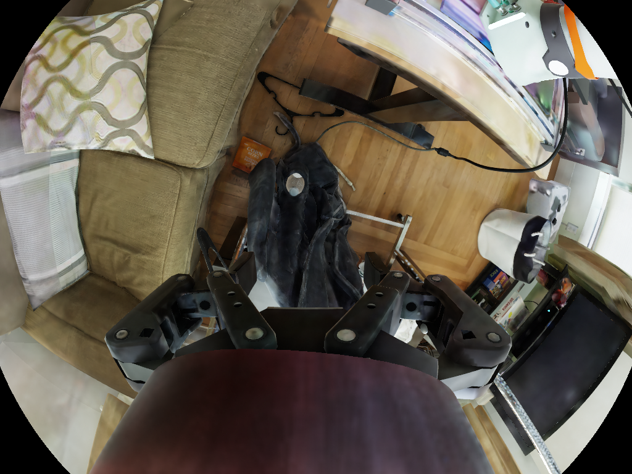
my fingertips and the dark garment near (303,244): how far apart?
a: 796 mm
b: 1441 mm
c: 440 mm
d: 2609 mm
c
With respect to the gripper, is pixel (419,20) located on the left or on the right?
a: left
b: right
b
Estimate the distance from the fingertips to pixel (392,63).
a: 551 mm
b: 236 mm
c: 361 mm
c
How far ahead, along the approach direction, is pixel (419,20) from the gripper fingers?
a: 69 mm
b: 34 mm
c: 137 mm
d: 17 mm
c
how much do we shift the wrist sideways to center the fingers on pixel (309,303)
8 mm left
As viewed from the wrist camera, by how much is pixel (419,20) above or below the gripper's line?
a: 305 mm down
b: 305 mm up
b
